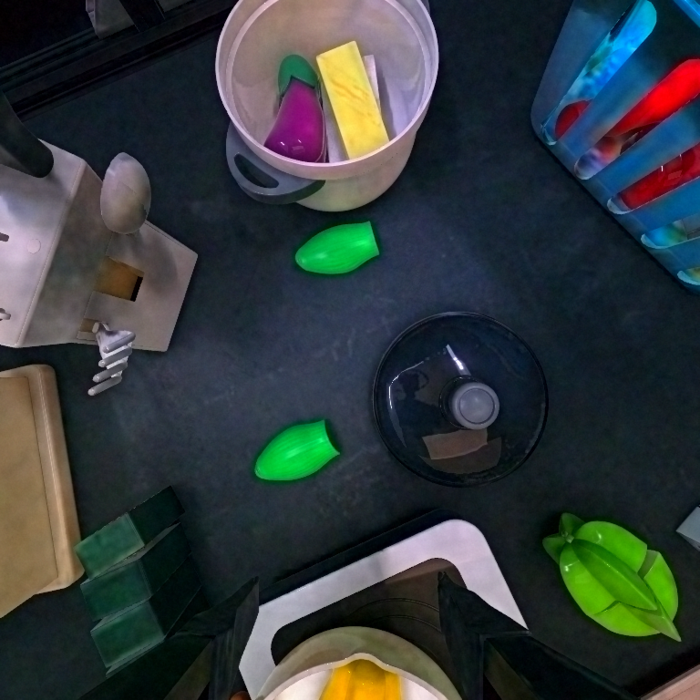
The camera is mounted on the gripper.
In the eye-in-hand camera, the up/down gap between the gripper's aim and the black round lid @ [451, 399] is 5.2 cm up.
The sideways and vertical offset from the gripper's axis to the dark green block @ [155, 623] is 10.5 cm to the left and 6.9 cm down.
The hand-frame displacement from the fingertips to the surface at [336, 587] is 0.6 cm to the left, 5.0 cm down and 4.9 cm forward.
The gap from the gripper tips to the green toy food @ [585, 570] is around 14.2 cm.
The lateral shift required before the jaws line up with the surface at [337, 643] is 0.5 cm to the left.
The surface at [649, 559] sits 17.7 cm from the gripper's fingertips.
Only counting the approach direction, the black round lid @ [451, 399] is forward of the fingertip plane by 6.3 cm.
Compared with the jaws, the black round lid @ [451, 399] is off to the right.
